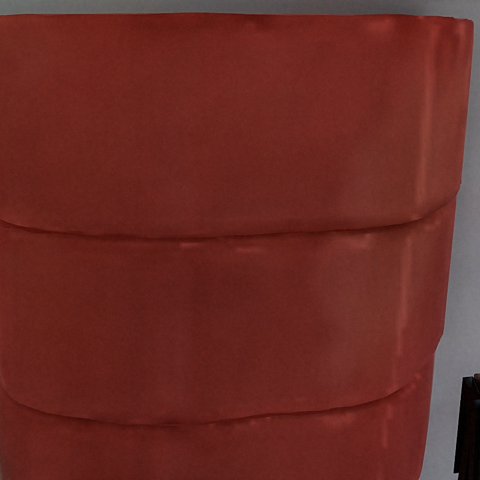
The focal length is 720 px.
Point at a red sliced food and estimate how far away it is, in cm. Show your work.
Position in the image: (305, 138)
Opposite edges: (218, 13), (220, 236)
Apparent span = √((220 − 218)² + (236 − 13)²) = 223 px
True span ≈ 3.1 cm
Distance = focal length × true span / apparent span = 720 × 3.1 / 223 = 10.0 cm
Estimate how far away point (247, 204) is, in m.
0.10
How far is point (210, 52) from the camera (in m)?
0.10
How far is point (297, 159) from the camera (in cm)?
10.3
